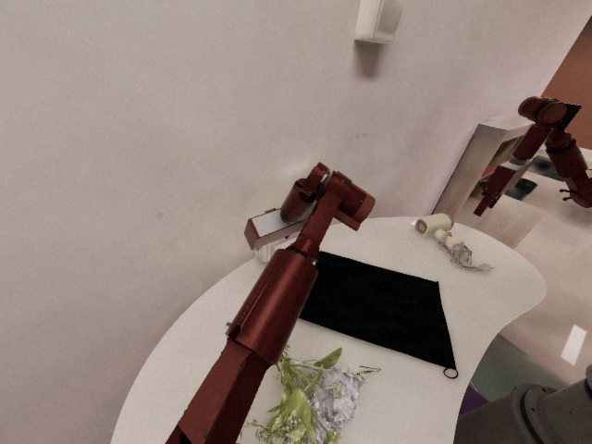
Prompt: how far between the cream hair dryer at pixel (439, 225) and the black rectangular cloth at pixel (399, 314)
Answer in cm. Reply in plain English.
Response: The 3D distance between the cream hair dryer at pixel (439, 225) and the black rectangular cloth at pixel (399, 314) comes to 42.1 cm.

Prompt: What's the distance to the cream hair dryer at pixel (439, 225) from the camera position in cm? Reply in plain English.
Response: The camera is separated from the cream hair dryer at pixel (439, 225) by 81.5 cm.

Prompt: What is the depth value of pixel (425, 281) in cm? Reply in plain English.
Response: Pixel (425, 281) appears at a camera distance of 65.5 cm.

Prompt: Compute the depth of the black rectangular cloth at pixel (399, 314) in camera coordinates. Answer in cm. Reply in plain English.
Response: The camera is separated from the black rectangular cloth at pixel (399, 314) by 56.5 cm.

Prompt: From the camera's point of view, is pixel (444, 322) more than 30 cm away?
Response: yes

